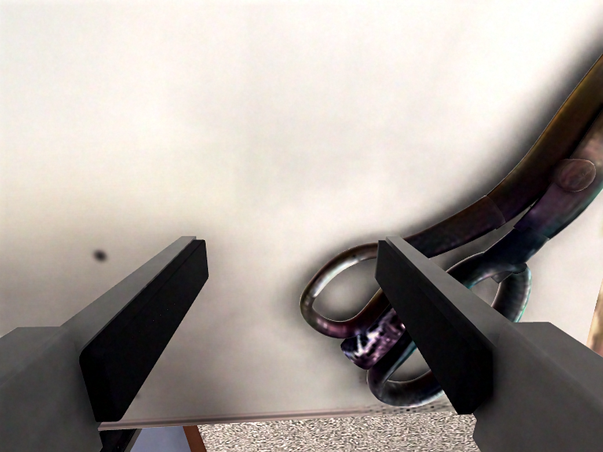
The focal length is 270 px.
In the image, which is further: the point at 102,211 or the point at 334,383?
the point at 334,383

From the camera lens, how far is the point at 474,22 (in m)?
0.095

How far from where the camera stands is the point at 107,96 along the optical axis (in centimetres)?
10.0

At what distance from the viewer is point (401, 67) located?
0.325ft

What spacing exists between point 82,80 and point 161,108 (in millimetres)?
29

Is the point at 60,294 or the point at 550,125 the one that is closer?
the point at 550,125

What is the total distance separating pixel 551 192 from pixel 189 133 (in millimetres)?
136

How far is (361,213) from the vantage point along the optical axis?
0.115 m

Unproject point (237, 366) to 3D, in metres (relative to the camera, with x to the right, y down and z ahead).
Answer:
(-0.032, 0.071, 0.138)

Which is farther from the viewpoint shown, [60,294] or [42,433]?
[60,294]

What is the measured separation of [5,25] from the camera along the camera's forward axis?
0.093 metres

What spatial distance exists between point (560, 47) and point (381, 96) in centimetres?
6.5

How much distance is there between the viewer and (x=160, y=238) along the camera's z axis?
11.7cm

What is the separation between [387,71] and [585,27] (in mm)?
70

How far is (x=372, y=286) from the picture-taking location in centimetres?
12.6

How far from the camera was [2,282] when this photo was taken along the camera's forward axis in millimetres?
122

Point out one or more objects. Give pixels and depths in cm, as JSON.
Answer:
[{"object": "scissors", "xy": [572, 175], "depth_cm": 9.3}]

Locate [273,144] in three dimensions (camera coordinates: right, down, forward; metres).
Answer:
(-0.011, -0.032, 0.106)
